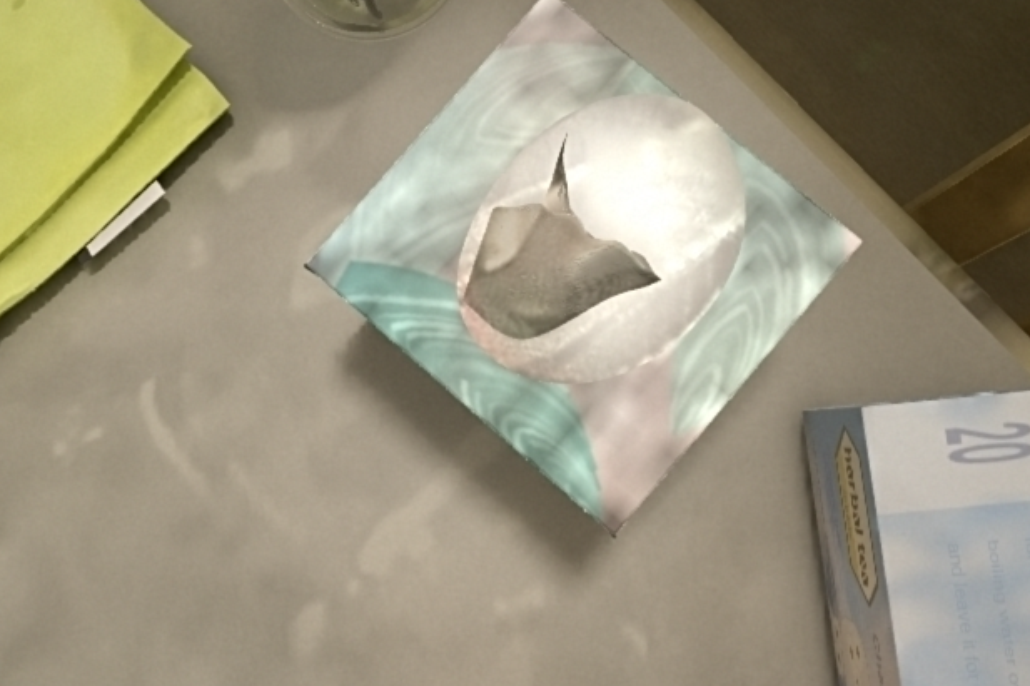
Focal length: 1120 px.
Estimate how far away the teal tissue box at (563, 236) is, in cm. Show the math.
True size ≈ 11.2 cm
Opposite edges: (432, 121), (737, 389)
Size in the image = sqrt((737 - 432)^2 + (389 - 121)^2) = 406 px
Distance from the camera = focal length * true size / size in the image = 1120 * 11.2 / 406 = 30.9 cm
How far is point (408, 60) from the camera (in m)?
0.453
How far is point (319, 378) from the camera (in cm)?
43.8
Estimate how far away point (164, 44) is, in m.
0.426
